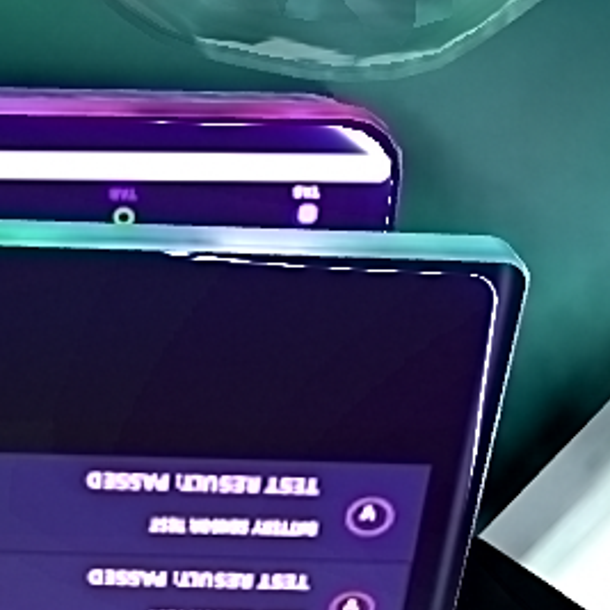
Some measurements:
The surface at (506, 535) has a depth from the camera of 19.6 centimeters.
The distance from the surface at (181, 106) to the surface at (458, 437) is 5.5 centimeters.
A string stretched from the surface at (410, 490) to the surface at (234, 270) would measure 3.1 centimeters.
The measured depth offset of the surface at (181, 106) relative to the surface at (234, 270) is 3.7 centimeters.
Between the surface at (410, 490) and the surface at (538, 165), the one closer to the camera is the surface at (410, 490).
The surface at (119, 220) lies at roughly 13.2 centimeters from the camera.
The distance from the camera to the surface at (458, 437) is 10.5 centimeters.
